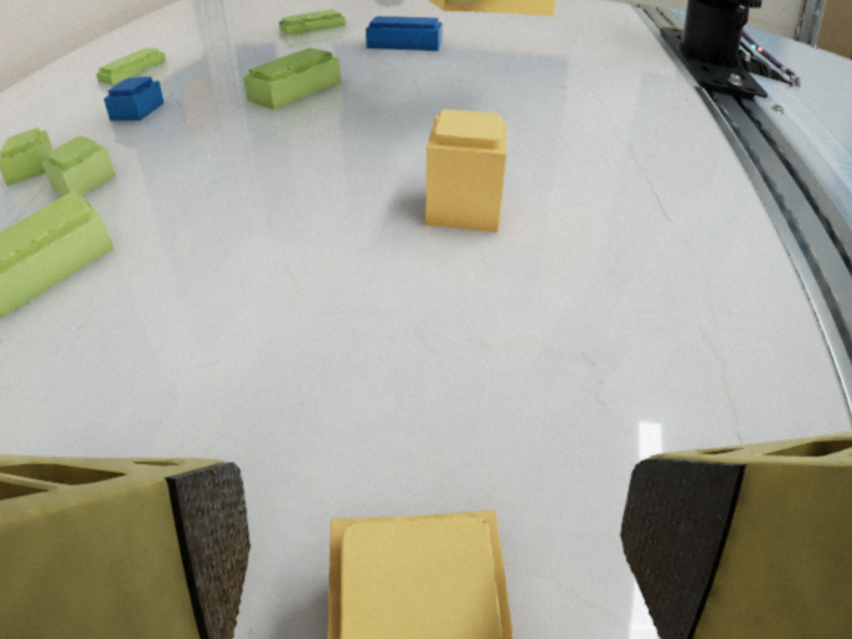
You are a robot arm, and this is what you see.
To center on the small blue toy brick near 119,104, the arm must translate left.
Measured against the claw, the long green toy brick near 36,258 lies left.
To line the gripper up with the small green toy brick near 91,161, it should move seventeen centimetres to the left and eight centimetres up.
Compared with the jaws, the point at 259,201 is off to the left.
